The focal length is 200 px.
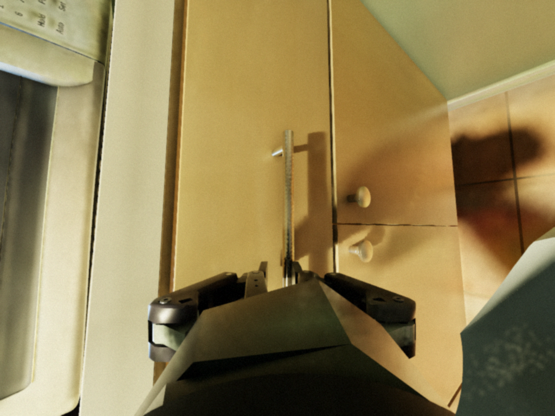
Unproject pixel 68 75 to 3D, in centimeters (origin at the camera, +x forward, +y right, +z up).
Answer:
(23.1, -23.9, 15.2)

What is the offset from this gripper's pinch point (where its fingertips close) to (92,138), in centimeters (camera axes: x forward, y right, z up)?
(5.5, -23.2, 14.7)

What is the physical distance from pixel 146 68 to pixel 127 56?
0.49 inches

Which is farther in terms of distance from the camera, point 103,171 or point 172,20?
point 172,20

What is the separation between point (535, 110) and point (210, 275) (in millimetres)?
943

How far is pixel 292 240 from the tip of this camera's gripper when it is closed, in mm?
32

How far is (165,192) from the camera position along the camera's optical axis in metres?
0.187

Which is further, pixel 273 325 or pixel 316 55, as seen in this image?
pixel 316 55

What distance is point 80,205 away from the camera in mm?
242

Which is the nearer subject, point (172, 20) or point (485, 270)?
point (172, 20)

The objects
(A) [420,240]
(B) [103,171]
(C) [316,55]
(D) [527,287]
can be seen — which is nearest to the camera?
(D) [527,287]

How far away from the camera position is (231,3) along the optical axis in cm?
21.1

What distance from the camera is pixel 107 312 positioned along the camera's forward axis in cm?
13.3

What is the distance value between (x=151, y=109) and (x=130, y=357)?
0.594ft

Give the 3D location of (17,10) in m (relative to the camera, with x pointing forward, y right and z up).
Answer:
(0.212, -0.273, 0.207)

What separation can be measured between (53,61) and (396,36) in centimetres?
60.6

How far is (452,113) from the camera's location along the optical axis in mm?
720

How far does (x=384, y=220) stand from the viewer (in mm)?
362

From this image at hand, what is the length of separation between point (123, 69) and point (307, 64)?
0.720 ft

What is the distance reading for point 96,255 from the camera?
0.132m

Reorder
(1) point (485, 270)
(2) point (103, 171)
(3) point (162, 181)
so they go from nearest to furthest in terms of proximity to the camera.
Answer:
(2) point (103, 171), (3) point (162, 181), (1) point (485, 270)

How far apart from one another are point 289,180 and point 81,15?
324 mm

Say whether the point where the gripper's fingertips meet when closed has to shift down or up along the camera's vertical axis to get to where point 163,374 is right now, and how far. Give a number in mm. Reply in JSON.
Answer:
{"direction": "up", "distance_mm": 26}

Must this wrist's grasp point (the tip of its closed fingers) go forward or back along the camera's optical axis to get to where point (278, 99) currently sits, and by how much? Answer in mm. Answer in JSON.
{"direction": "forward", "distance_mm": 45}

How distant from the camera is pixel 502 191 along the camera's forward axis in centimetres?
61.3

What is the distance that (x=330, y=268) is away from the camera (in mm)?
271

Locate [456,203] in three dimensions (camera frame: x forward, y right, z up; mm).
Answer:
(696, 618, 16)
